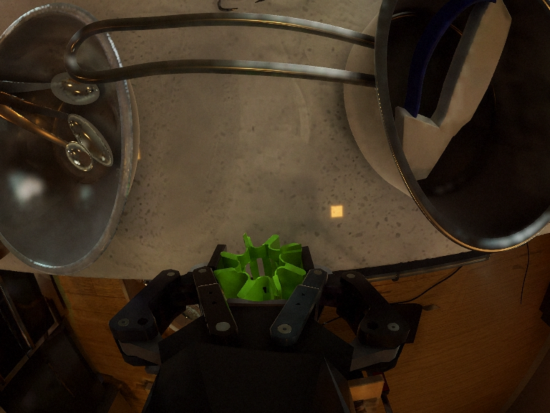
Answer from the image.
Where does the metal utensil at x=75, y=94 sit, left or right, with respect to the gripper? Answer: Left, that's it.
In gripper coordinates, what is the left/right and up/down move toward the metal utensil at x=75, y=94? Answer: Move the gripper 159 mm left and 135 mm up.
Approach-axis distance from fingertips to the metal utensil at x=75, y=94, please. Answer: Approx. 7 mm.
